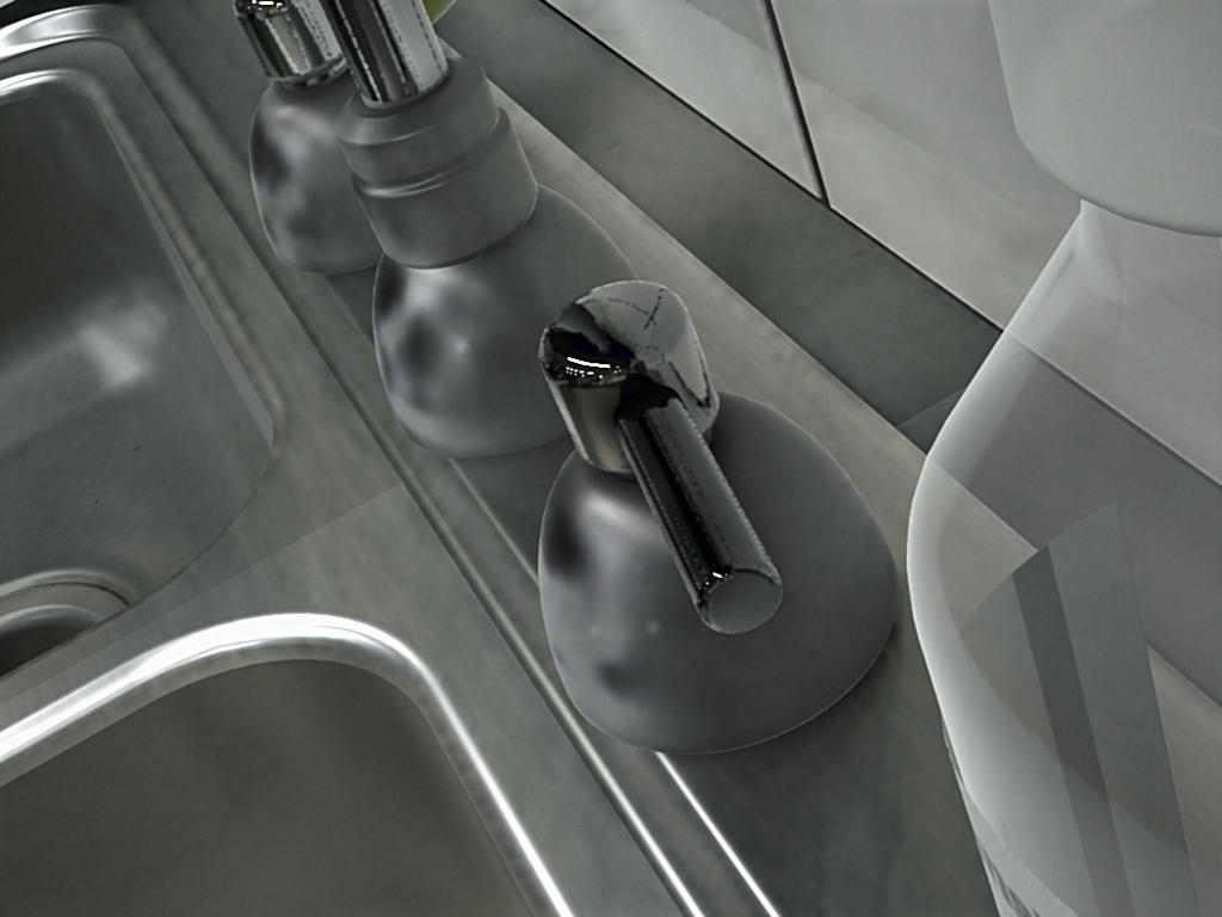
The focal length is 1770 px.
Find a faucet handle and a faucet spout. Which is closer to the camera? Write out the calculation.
Faucet handle: pixel (647, 338), depth ~ 26.0 cm
Faucet spout: pixel (386, 31), depth ~ 32.8 cm
Comparison: 26.0 < 32.8
Closer to the camera: faucet handle
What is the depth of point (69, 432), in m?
0.693
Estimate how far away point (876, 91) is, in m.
0.341
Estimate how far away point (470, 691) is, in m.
0.328
